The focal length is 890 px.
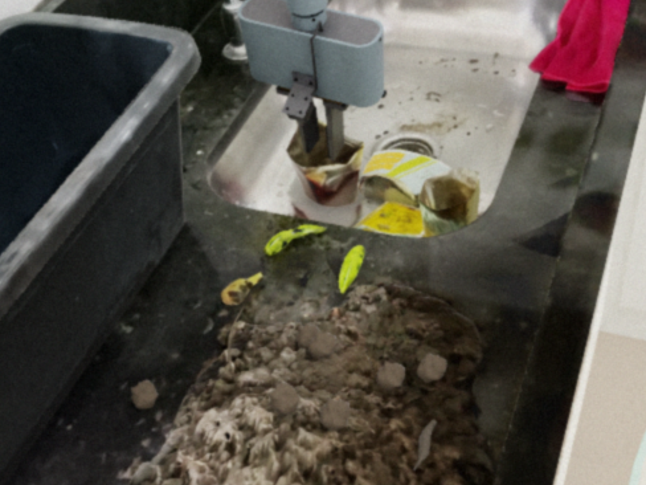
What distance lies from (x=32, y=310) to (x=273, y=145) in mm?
519

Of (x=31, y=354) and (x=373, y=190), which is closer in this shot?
(x=31, y=354)

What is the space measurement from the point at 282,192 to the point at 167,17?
0.898 feet

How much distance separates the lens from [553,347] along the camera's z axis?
2.456 ft

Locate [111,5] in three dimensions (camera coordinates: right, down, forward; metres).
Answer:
(-0.247, -0.276, 1.045)

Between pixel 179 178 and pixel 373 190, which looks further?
pixel 373 190

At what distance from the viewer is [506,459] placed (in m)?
0.679

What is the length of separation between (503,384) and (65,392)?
0.382 meters

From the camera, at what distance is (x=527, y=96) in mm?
1228

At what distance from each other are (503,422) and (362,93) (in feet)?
1.252

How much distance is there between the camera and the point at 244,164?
109.7 cm

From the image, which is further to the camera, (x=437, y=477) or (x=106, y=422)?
(x=106, y=422)

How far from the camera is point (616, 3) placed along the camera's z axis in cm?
112.0

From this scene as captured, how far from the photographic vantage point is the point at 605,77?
3.343 ft

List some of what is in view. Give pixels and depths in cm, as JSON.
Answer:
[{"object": "green plant pod", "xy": [303, 229], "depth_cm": 90.0}]

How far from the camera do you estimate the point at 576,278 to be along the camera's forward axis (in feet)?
2.625

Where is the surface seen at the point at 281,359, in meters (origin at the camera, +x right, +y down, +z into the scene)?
(-0.036, 0.102, 0.775)

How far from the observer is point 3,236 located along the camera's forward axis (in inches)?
35.26
